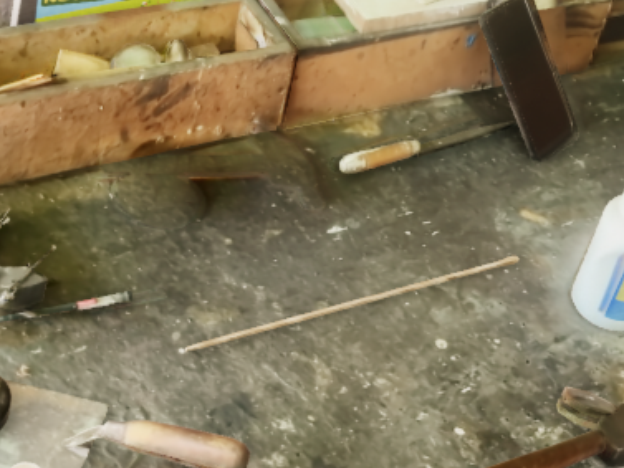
checking depth order, the surface at x=30, y=465 or the surface at x=316, y=12 nearer the camera?
Answer: The surface at x=30, y=465
checking depth order, the black phone near x=542, y=138 or the surface at x=192, y=448 nearer the camera?
Answer: The surface at x=192, y=448
Work out how far the surface at x=381, y=154 is from the camera's viewpoint.
Answer: About 1.49 meters
I want to know how far the surface at x=90, y=116 is from the camera.
Answer: About 1.37 meters
Give me the depth of the surface at x=110, y=144.
Answer: About 1.41 meters
The surface at x=192, y=129 is how far from the camera?
Answer: About 1.45 meters
